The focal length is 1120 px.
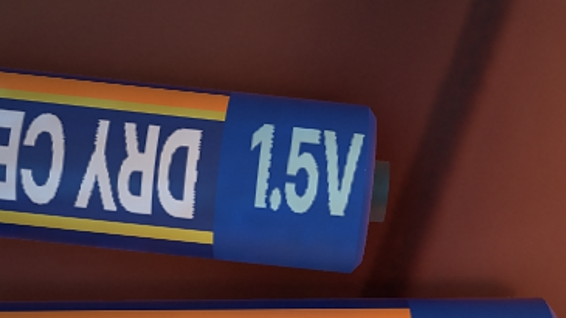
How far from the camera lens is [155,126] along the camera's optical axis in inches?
3.37

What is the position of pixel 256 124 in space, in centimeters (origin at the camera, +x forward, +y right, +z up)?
(8.6, -0.2, 0.3)

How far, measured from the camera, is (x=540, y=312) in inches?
3.43

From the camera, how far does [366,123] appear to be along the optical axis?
8.7 centimetres

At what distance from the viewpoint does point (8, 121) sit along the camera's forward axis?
85 mm

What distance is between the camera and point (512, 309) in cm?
8.8

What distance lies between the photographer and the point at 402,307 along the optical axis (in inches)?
3.47

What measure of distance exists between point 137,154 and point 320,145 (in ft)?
0.04

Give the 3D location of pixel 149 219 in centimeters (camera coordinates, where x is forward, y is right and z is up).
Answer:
(8.6, -1.0, -0.5)

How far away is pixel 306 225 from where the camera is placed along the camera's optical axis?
0.279ft

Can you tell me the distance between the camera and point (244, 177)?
0.09 meters
